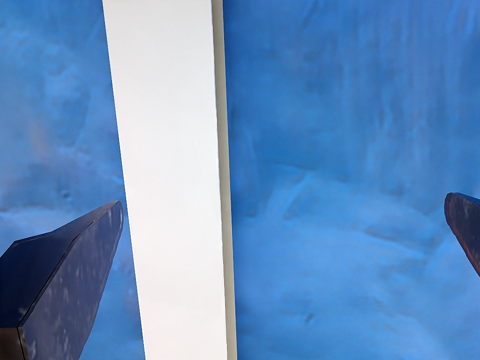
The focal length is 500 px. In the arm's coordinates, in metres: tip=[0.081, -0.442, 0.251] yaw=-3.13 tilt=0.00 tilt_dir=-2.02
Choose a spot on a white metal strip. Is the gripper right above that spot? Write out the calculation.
White metal strip: pixel (189, 272)
Going straight down, the gripper lands at: (259, 86)
Offset right in the image ≈ -0.040 m
Offset up in the image ≈ -0.087 m
Image right, in the arm's axes = (cos(yaw), sin(yaw)) = (cos(-3.13), sin(-3.13)) = (-1.000, -0.012)
Image up, in the arm's axes = (-sin(yaw), cos(yaw)) = (0.012, -1.000)
Move = offset right · image right + offset up · image up = -0.040 · (-1.000, -0.012) + (-0.087) · (0.012, -1.000) = (0.039, 0.087) m
Target = tip + move = (0.081, -0.442) + (0.039, 0.087) = (0.120, -0.355) m
Length of the move = √(0.039² + 0.087²) = 0.095 m
Lined up (within 0.02 m)? 0.095 ≥ 0.02, so no
